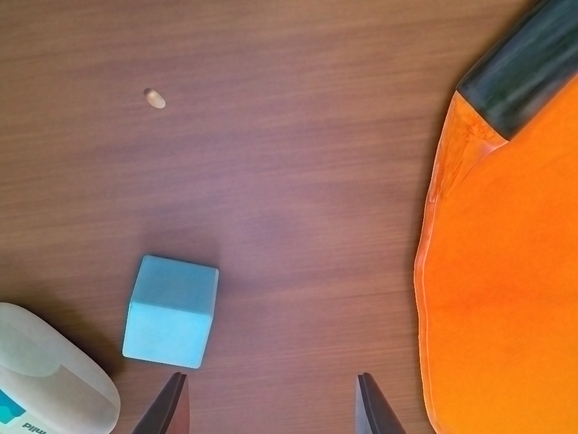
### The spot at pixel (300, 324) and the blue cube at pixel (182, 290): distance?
around 0.048 metres

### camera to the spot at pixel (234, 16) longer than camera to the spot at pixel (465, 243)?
no

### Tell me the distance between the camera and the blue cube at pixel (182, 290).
around 0.177 metres

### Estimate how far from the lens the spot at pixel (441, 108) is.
around 0.161 metres

